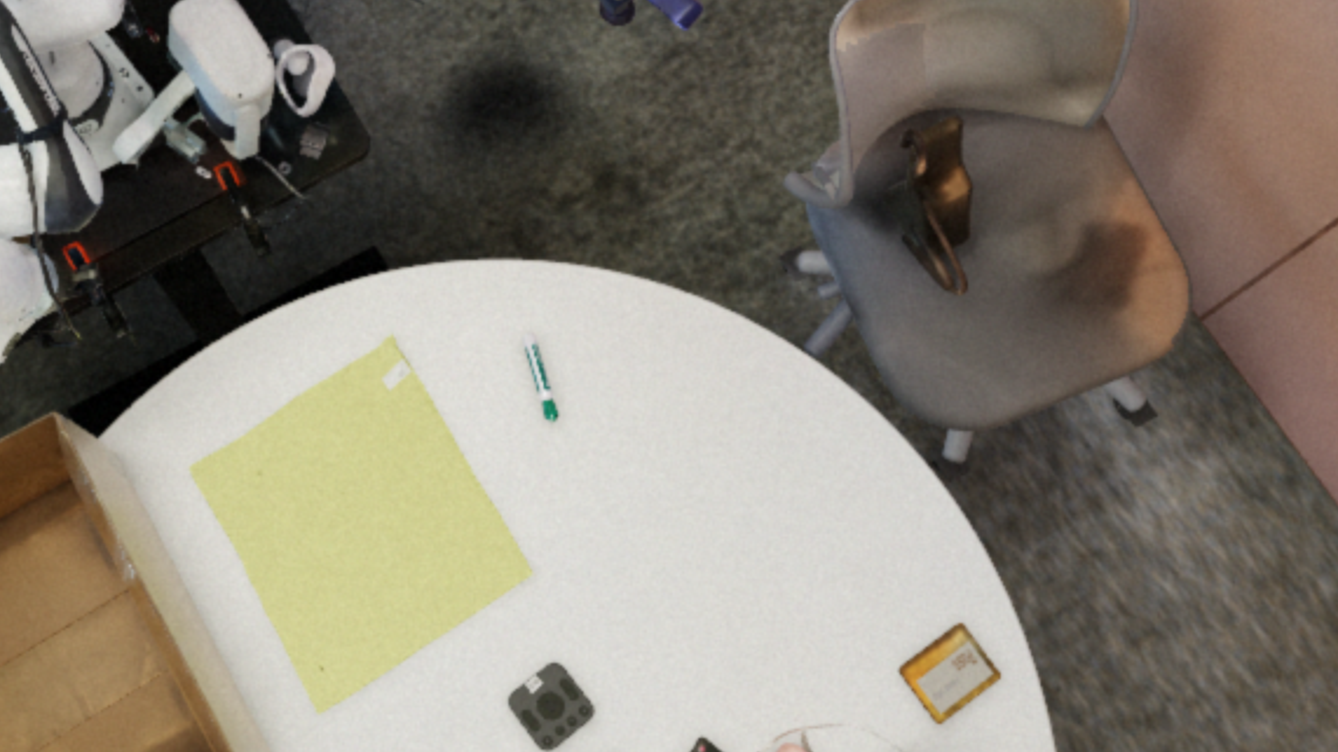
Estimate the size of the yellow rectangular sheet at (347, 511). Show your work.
Real span ≈ 36.1 cm
Opposite edges: (285, 405), (426, 644)
Span in the image = √((426 − 285)² + (644 − 405)²) = 277 px
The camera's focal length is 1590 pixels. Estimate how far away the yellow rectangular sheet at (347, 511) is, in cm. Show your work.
Distance = focal length × real span / span in the image = 1590 × 36.1 / 277 = 207.2 cm
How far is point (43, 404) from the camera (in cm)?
286.6
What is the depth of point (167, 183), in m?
2.154
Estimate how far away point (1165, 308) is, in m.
2.343
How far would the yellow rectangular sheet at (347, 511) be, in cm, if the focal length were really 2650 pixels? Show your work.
Distance = focal length × real span / span in the image = 2650 × 36.1 / 277 = 345.4 cm
